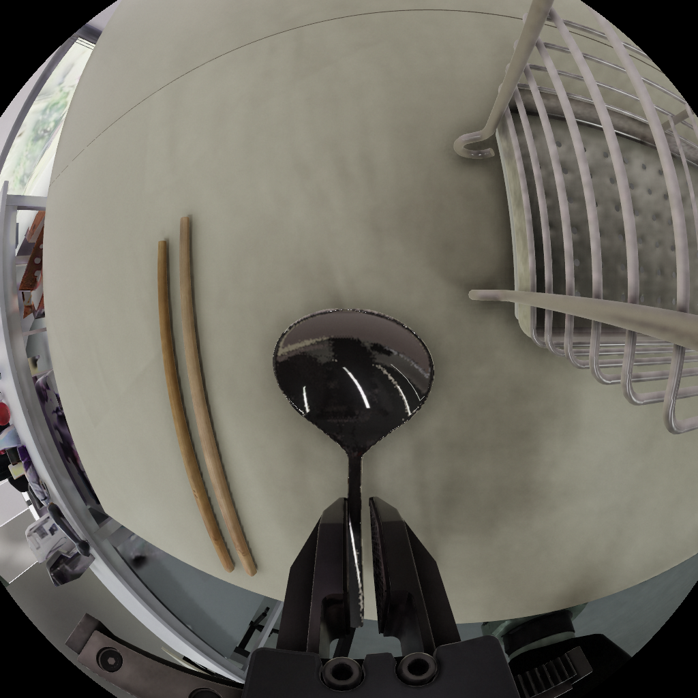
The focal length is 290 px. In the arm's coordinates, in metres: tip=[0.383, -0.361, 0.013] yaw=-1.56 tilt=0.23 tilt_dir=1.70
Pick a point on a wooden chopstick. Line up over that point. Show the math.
Wooden chopstick: at (221, 500)
Going straight down, the gripper lands at: (365, 470)
Error right in the image ≈ -0.083 m
Error up in the image ≈ -0.038 m
Image right, in the arm's axes = (cos(yaw), sin(yaw)) = (cos(-1.56), sin(-1.56)) = (0.011, -1.000)
Image up, in the arm's axes = (-sin(yaw), cos(yaw)) = (1.000, 0.011)
Move = error right * image right + error up * image up = -0.083 * (0.011, -1.000) + (-0.038) * (1.000, 0.011) = (-0.039, 0.083) m
Target = tip + move = (0.383, -0.361) + (-0.039, 0.083) = (0.344, -0.278) m
Length of the move = sqrt((-0.039)^2 + 0.083^2) = 0.092 m
Lined up before moving (within 0.02 m)? 0.092 >= 0.02, so no
